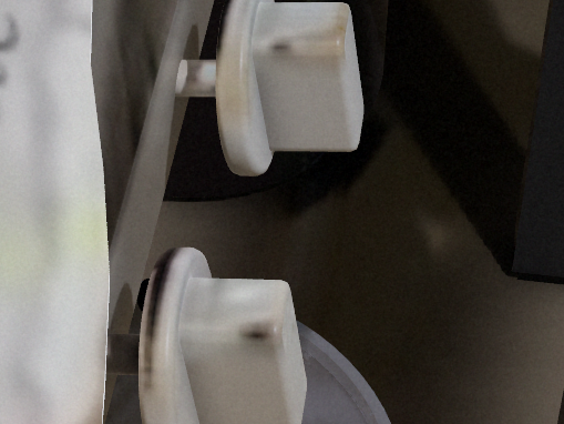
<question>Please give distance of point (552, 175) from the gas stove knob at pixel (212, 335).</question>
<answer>approx. 94.8cm</answer>
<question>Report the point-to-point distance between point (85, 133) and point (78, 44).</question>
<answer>approx. 1.4cm</answer>
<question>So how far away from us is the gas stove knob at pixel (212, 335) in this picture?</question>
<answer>approx. 35.4cm</answer>
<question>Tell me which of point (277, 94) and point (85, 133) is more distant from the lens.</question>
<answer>point (277, 94)</answer>
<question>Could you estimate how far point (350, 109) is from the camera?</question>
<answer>approx. 40.8cm</answer>
